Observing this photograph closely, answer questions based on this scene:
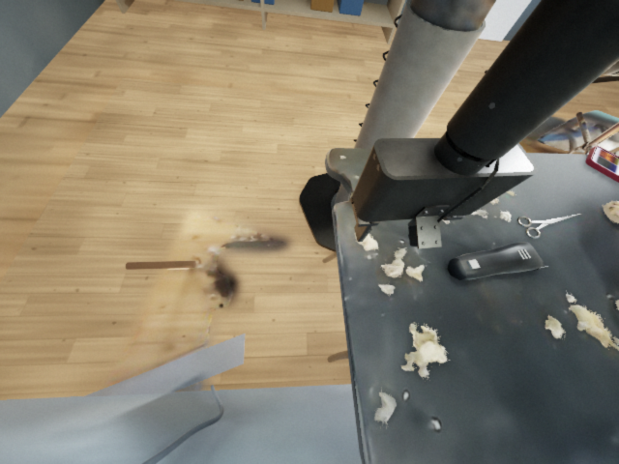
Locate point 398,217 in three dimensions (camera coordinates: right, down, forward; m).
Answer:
(0.097, -0.015, 0.233)

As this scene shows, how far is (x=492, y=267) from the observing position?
346mm

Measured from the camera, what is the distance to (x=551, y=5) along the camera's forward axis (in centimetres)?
10.1

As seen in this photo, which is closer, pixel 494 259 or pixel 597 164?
pixel 494 259

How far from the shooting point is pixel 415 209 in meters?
0.219

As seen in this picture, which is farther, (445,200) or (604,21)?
(445,200)

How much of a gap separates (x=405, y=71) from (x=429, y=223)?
1.604ft

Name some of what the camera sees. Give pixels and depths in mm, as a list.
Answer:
- silver grooming scissors (544, 222): 436 mm
- black hair clipper (503, 254): 356 mm
- smartphone (597, 160): 529 mm

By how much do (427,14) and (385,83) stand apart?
0.151 m

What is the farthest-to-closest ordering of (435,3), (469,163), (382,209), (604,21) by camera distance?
1. (435,3)
2. (382,209)
3. (469,163)
4. (604,21)

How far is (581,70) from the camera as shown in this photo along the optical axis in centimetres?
10.5

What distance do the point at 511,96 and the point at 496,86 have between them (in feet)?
0.034

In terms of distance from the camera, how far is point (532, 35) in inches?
4.30

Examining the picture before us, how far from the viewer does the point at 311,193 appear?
119.6cm

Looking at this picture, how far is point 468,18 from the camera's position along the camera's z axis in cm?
42.4

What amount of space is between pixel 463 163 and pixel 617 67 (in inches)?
28.42

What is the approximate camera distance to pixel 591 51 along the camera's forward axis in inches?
3.90

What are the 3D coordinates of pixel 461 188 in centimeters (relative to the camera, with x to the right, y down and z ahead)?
(13.7, -3.9, 19.3)
